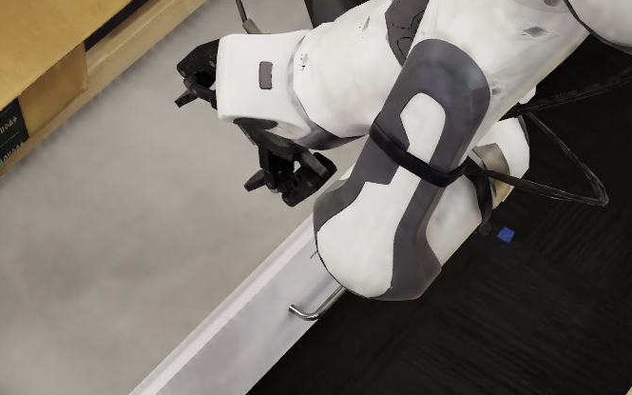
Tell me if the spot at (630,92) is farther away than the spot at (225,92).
yes
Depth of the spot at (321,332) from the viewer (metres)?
Roughly 2.68 metres.
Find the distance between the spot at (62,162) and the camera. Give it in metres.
Depth: 1.97 metres.
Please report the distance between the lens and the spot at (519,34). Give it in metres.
Estimated at 1.13 metres.
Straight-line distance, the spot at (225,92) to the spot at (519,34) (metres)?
Roughly 0.31 metres.
